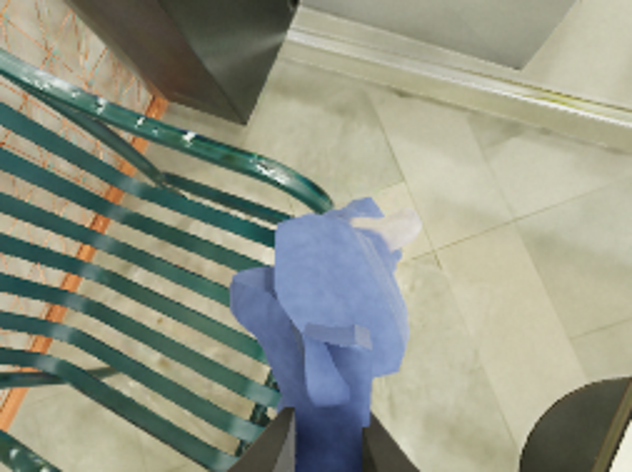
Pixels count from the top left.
1. Could you estimate how far the spot at (76, 285) is from the camera?
That's 1258 mm.
2. Depth estimate for the spot at (350, 460), please.
Close to 94 mm.
3. Identify the one closer to the camera: the spot at (143, 118) or the blue cloth @ (340, 338).
Should be the blue cloth @ (340, 338).
4. Range to the spot at (146, 380)?
Estimated at 734 mm.
5. Judging by depth only, is the spot at (288, 318) nearer to the viewer than the spot at (196, 453)?
Yes.
6. Estimate the camera's range to the spot at (350, 363).
Its depth is about 90 mm.
